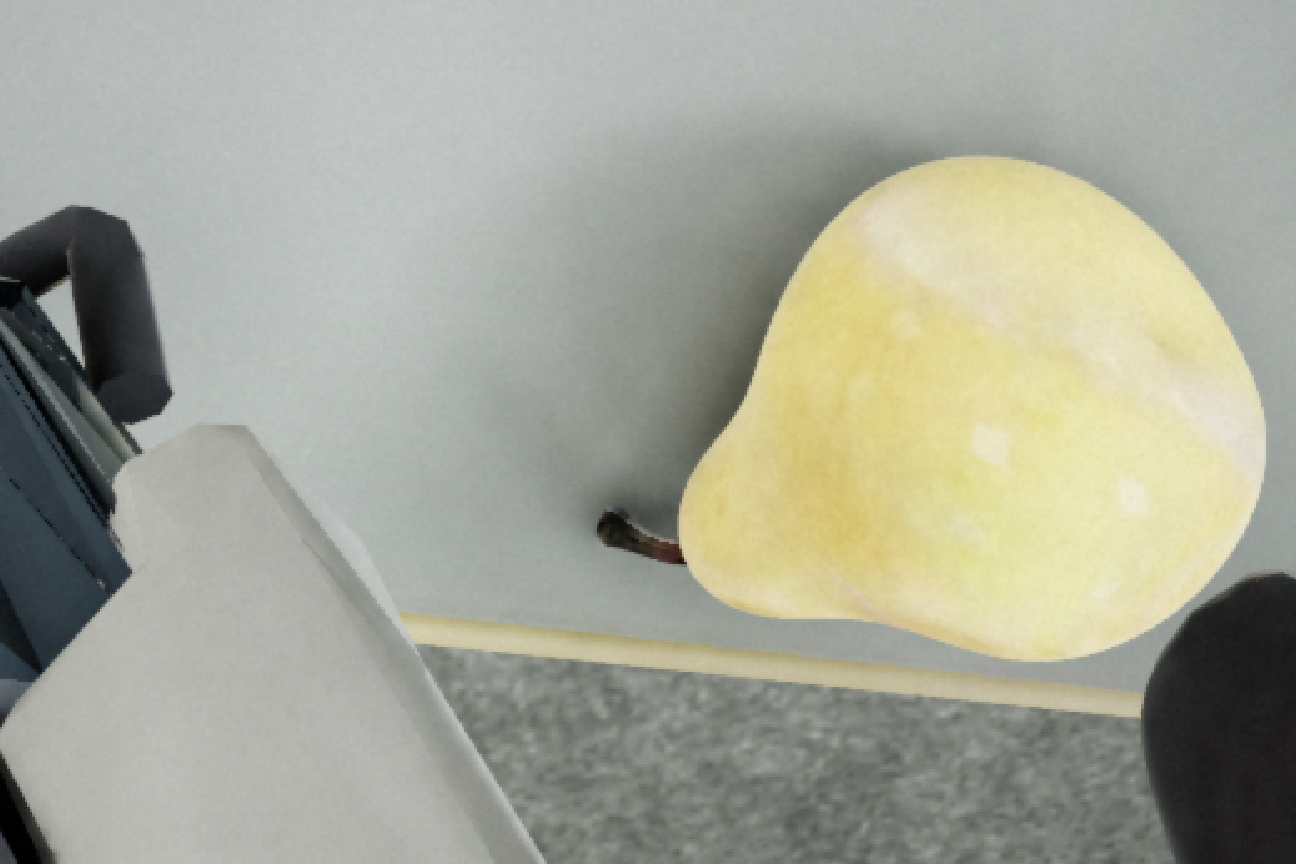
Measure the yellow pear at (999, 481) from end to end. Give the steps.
True span ≈ 6.3 cm
Opposite edges: (776, 307), (1171, 614)
Apparent span = √((1171 - 776)² + (614 - 307)²) = 500 px
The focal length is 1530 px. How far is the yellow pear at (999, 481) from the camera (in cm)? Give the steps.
Distance = focal length × true span / apparent span = 1530 × 6.3 / 500 = 19.3 cm
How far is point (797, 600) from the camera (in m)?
0.227
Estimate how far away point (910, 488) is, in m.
0.186
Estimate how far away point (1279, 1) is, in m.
0.225
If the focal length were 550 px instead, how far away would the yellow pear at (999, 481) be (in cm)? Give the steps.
Distance = focal length × true span / apparent span = 550 × 6.3 / 500 = 6.9 cm
